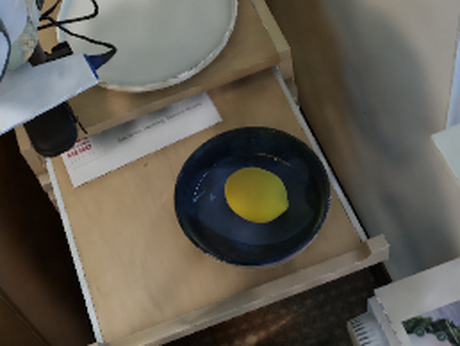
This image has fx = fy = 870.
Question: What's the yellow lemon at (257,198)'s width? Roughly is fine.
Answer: Probably around 7cm.

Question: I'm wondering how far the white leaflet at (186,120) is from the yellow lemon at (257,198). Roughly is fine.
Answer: I get 20cm.

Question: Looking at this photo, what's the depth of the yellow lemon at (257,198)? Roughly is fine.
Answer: I'd say 103cm.

